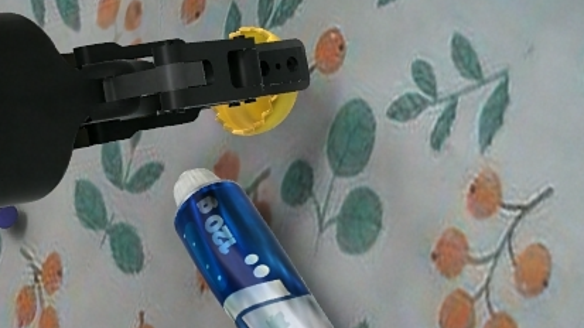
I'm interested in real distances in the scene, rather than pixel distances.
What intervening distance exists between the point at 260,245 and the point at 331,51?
0.094 m

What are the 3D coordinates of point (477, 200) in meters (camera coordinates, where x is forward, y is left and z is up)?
(0.757, -0.076, -0.015)

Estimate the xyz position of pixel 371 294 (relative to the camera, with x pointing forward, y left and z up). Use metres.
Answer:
(0.798, -0.034, -0.057)

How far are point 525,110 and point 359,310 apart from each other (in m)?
0.123

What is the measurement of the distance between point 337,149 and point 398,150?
0.040 meters

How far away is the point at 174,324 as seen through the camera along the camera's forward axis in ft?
2.960

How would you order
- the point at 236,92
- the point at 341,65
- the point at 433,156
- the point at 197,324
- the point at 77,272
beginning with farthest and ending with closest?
the point at 77,272 > the point at 197,324 > the point at 341,65 > the point at 433,156 > the point at 236,92

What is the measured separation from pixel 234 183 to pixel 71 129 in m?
0.166

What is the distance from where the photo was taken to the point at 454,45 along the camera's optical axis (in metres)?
0.775

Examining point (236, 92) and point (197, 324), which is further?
point (197, 324)

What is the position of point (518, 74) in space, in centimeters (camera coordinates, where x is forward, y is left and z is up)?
(74.5, -9.1, 3.6)

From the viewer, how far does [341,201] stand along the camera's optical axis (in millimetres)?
821

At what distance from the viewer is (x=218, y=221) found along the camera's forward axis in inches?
32.65

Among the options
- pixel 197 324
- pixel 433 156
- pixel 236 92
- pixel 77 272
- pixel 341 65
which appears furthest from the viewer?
pixel 77 272

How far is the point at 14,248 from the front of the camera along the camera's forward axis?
1022mm

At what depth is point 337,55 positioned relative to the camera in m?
0.834

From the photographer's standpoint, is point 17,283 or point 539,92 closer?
point 539,92

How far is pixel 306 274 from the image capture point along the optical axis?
2.731 feet

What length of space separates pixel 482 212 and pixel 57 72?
18.5cm

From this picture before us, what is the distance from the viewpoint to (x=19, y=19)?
0.706 meters

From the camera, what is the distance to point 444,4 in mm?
783

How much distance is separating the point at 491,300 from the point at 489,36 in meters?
0.109

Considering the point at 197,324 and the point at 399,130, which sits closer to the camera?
the point at 399,130
